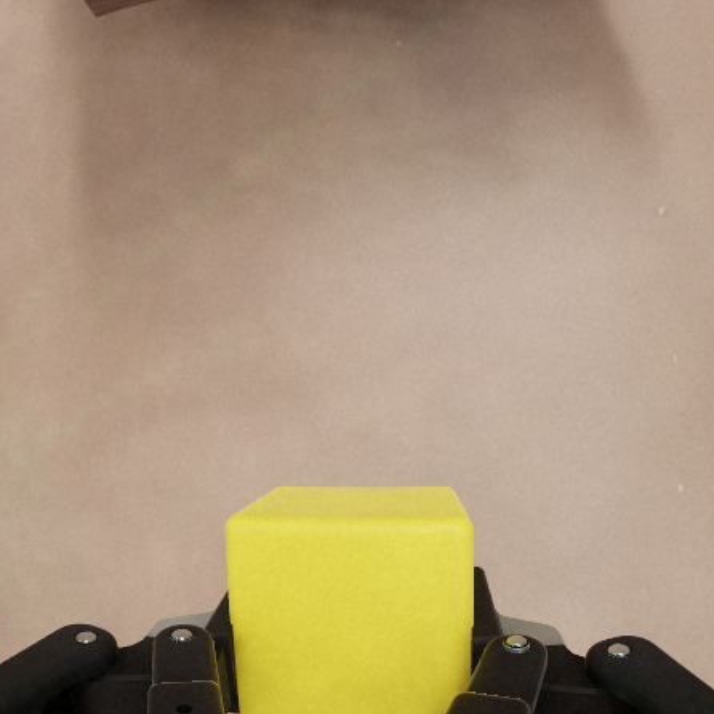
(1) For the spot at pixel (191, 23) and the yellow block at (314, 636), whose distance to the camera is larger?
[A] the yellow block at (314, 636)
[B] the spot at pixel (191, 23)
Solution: B
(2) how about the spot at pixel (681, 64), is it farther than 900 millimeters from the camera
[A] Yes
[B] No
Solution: B
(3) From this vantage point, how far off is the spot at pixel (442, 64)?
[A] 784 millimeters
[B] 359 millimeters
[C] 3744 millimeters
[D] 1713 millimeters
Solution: B
